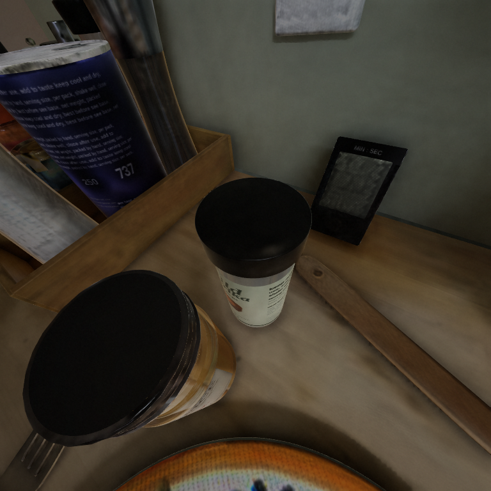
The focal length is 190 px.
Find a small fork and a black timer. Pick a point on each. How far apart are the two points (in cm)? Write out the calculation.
Small fork: pixel (15, 479), depth: about 11.3 cm
Black timer: pixel (345, 173), depth: about 17.7 cm
Offset in the image plane: about 31.2 cm
Depth offset = 17.7 - 11.3 = 6.4 cm
Distance = sqrt(offset in the image plane^2 + depth offset^2) = sqrt(31.2^2 + 6.4^2) = 31.8 cm
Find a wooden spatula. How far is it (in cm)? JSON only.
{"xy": [461, 397], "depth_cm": 11.6}
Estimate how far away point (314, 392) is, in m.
0.129
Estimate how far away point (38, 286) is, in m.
0.141
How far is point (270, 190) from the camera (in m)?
0.089
